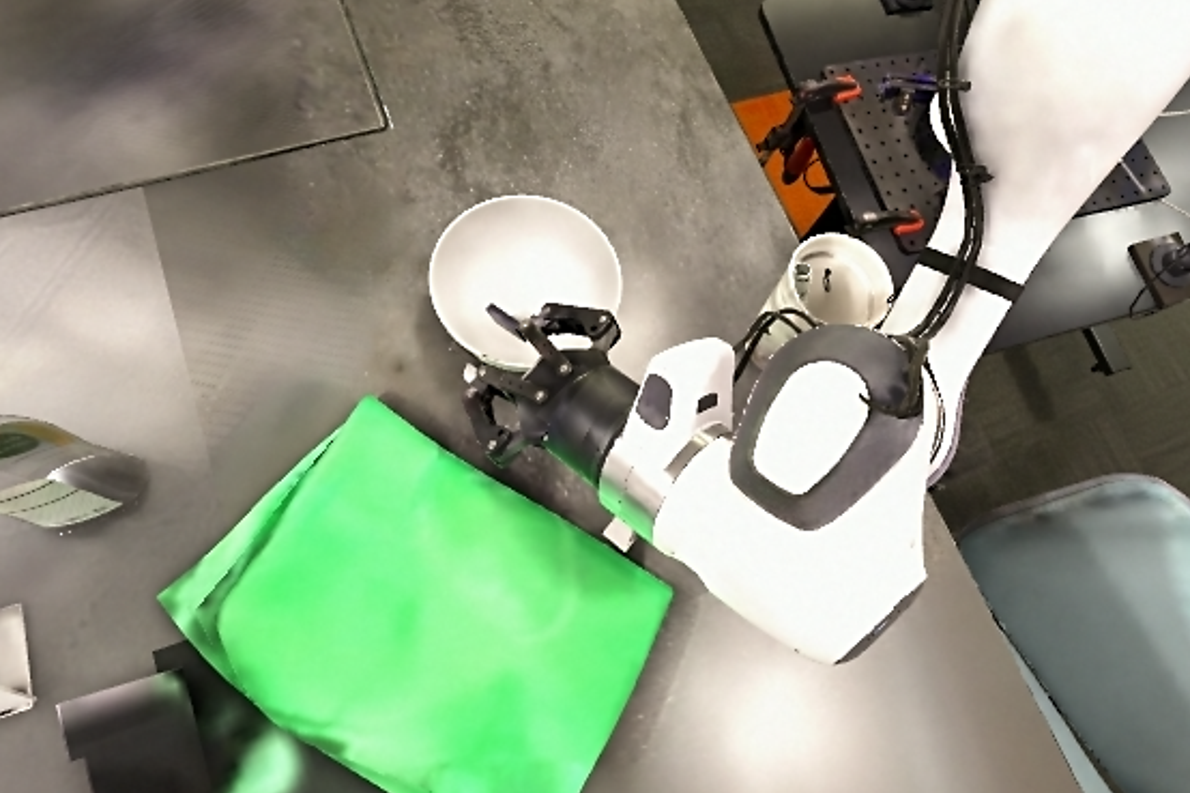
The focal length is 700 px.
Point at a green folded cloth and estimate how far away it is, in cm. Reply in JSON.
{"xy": [512, 624], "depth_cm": 56.3}
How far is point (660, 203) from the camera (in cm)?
75.1
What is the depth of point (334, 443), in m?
0.59
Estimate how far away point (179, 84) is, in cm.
70.9
